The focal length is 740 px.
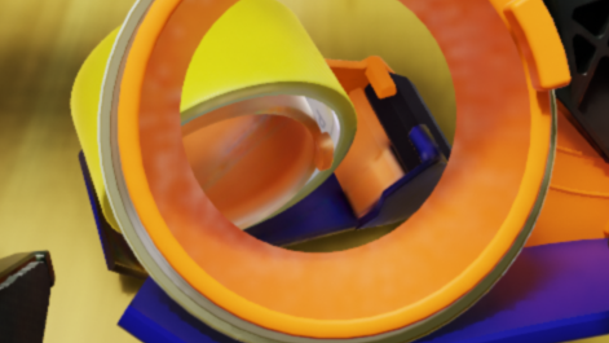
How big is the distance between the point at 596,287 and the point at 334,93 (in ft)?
0.398

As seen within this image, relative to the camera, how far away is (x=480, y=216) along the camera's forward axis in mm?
140

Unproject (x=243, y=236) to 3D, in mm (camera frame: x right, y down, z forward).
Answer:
(-14, 15, 174)

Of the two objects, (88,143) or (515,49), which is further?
(88,143)

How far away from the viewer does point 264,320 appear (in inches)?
5.00

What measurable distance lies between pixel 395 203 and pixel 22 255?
0.216m

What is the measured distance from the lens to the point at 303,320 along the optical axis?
128 millimetres

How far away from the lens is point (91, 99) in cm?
24.5

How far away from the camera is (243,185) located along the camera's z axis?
0.294m

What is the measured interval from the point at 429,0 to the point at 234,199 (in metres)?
0.155

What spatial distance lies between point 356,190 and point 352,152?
0.058ft

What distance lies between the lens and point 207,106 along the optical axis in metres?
0.222

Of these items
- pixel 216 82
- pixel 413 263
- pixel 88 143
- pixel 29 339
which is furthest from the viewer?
pixel 88 143

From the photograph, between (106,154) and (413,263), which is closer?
(106,154)

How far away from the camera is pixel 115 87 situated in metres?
0.128

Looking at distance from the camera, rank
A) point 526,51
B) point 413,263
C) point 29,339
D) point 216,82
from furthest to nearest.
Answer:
point 216,82, point 413,263, point 526,51, point 29,339

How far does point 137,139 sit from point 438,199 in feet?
0.251

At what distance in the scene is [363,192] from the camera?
31.2 cm

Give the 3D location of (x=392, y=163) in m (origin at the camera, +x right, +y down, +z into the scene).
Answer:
(0.036, -0.003, 0.308)

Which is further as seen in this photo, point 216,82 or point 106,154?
point 216,82

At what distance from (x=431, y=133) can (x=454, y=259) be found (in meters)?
0.168

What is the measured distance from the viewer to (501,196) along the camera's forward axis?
13.4 cm

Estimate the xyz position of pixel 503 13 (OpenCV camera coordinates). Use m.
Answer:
(0.033, -0.026, 0.123)
